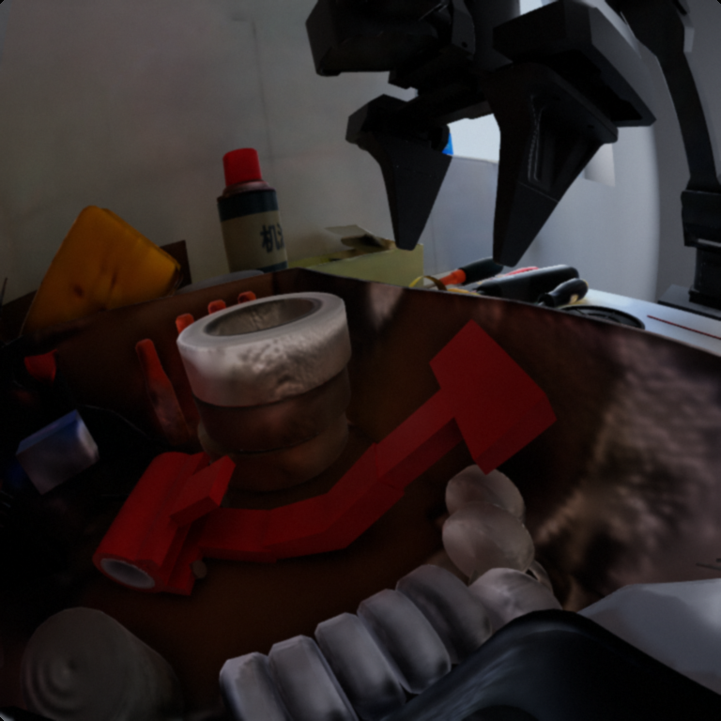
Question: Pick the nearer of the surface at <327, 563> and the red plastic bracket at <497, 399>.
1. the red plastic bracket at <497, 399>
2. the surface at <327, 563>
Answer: 1

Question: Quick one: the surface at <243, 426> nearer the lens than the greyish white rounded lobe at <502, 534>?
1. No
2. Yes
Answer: 1

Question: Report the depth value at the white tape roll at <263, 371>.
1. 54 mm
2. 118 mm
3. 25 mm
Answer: 2

